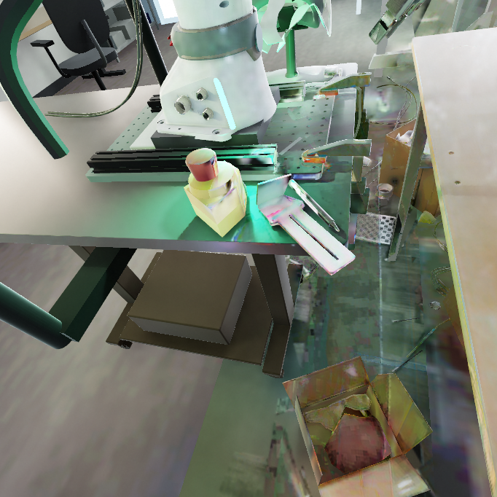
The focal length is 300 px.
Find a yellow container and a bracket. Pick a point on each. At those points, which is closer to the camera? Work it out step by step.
Yellow container: pixel (226, 197), depth ≈ 40.0 cm
Bracket: pixel (271, 191), depth ≈ 44.3 cm
Comparison: 40.0 < 44.3
Closer: yellow container
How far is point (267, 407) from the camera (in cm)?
113.1
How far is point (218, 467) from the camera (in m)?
1.041
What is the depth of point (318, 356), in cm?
121.5
